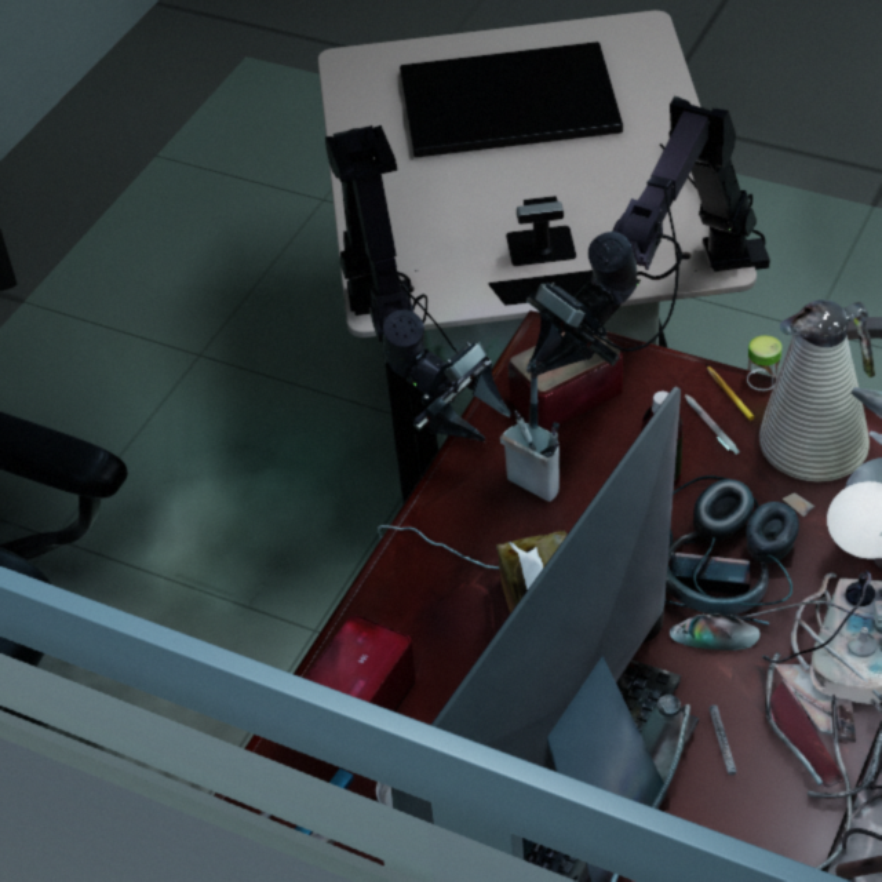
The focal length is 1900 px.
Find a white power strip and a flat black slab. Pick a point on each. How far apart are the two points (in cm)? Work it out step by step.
White power strip: pixel (842, 633), depth ≈ 257.2 cm
Flat black slab: pixel (576, 77), depth ≈ 351.2 cm
Offset in the image plane ≈ 97.4 cm
Depth offset = 351.2 - 257.2 = 94.0 cm
Distance = √(offset in the image plane² + depth offset²) = √(97.4² + 94.0²) = 135.4 cm
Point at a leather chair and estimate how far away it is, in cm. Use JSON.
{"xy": [17, 444], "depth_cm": 308.3}
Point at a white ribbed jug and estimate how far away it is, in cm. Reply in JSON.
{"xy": [834, 429], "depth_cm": 275.7}
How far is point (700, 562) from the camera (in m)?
2.668
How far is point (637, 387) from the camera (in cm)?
296.8
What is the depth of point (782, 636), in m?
2.618
